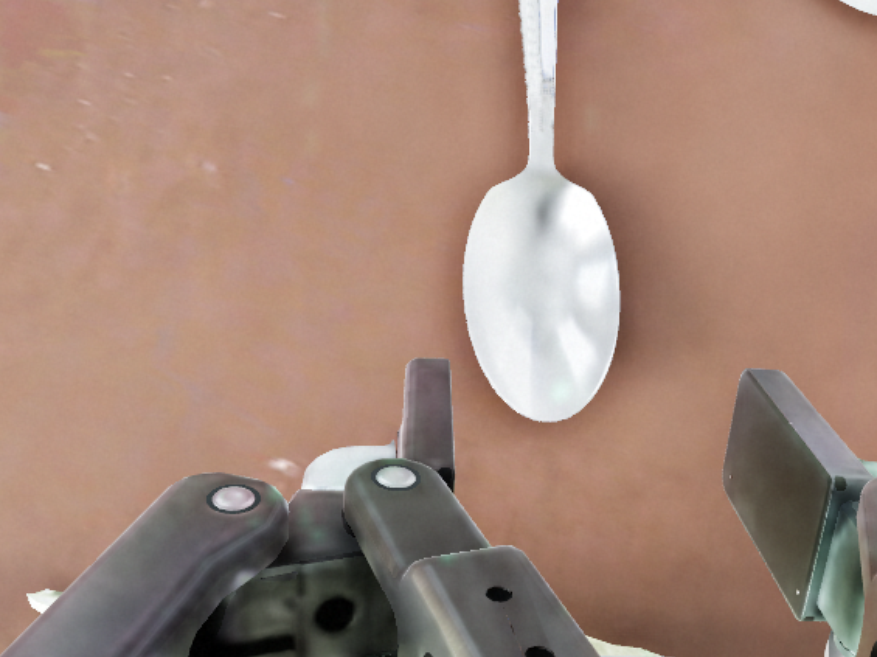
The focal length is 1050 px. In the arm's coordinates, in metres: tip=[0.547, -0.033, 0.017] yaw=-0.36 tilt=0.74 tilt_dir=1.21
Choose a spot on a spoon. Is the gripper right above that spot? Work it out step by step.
Spoon: pixel (534, 288)
Going straight down, the gripper lands at: (539, 474)
Offset right in the image ≈ -0.001 m
Offset up in the image ≈ 0.041 m
Image right, in the arm's axes = (cos(yaw), sin(yaw)) = (cos(-0.36), sin(-0.36)) = (0.936, -0.352)
Image up, in the arm's axes = (-sin(yaw), cos(yaw)) = (0.352, 0.936)
Move = offset right * image right + offset up * image up = -0.001 * (0.936, -0.352) + 0.041 * (0.352, 0.936) = (0.013, 0.039) m
Target = tip + move = (0.547, -0.033) + (0.013, 0.039) = (0.560, 0.006) m
Length of the move = sqrt(0.013^2 + 0.039^2) = 0.041 m
Lined up (within 0.02 m)? 0.041 >= 0.02, so no
